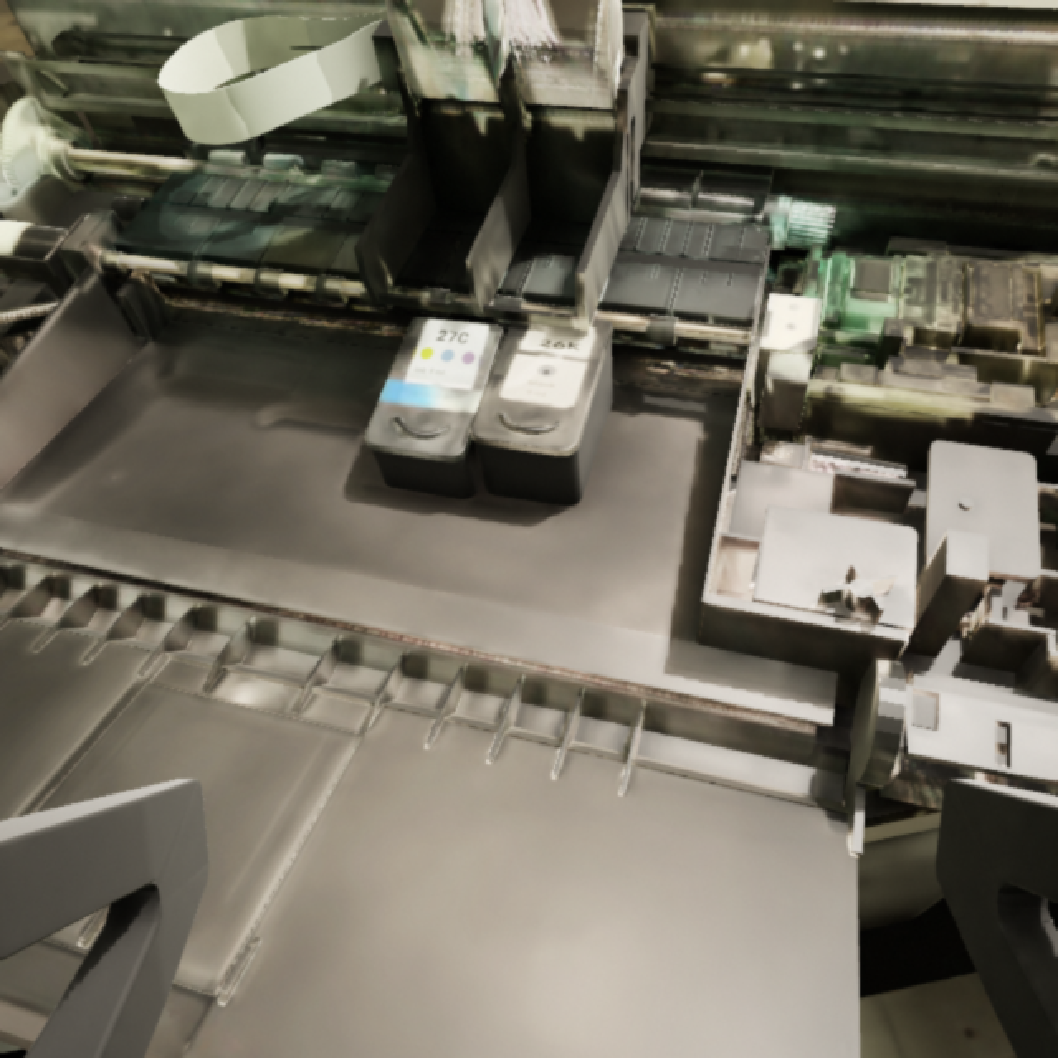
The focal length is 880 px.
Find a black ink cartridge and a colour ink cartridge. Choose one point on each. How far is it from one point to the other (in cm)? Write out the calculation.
Black ink cartridge: pixel (566, 392), depth: about 26.6 cm
Colour ink cartridge: pixel (435, 405), depth: about 27.2 cm
Offset in the image plane: about 4.0 cm
Depth offset = 27.2 - 26.6 = 0.6 cm
Straight-line distance = sqrt(offset in the image plane^2 + depth offset^2) = sqrt(4.0^2 + 0.6^2) = 4.0 cm
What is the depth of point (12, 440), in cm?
29.7
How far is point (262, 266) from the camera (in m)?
0.325
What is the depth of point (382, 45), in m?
0.287
